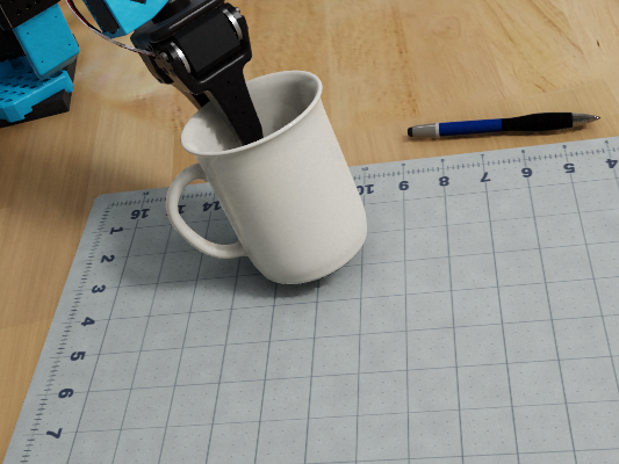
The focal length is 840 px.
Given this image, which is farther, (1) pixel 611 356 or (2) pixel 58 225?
(2) pixel 58 225

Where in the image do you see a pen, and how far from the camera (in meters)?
(426, 130), 0.556 meters

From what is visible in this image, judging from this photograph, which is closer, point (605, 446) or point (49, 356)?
point (605, 446)

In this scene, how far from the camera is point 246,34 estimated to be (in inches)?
17.61

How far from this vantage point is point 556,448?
38.7 centimetres

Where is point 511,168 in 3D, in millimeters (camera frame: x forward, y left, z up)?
(522, -126, 39)

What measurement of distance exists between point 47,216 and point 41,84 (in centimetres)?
13.8

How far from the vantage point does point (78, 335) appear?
19.68 inches

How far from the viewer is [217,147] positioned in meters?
0.48

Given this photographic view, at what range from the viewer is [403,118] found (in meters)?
0.58

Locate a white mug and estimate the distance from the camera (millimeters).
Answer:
(290, 183), 433 millimeters

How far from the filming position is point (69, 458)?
0.44 m

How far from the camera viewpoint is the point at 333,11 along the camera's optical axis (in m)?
0.70

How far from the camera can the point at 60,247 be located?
563 mm

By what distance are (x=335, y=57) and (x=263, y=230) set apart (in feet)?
0.81

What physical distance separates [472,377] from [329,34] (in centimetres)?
35.1

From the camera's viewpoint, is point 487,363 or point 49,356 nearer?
point 487,363

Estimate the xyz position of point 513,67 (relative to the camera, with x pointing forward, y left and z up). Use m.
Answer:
(0.597, -0.146, 0.117)

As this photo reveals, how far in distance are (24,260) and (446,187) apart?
28.2 centimetres
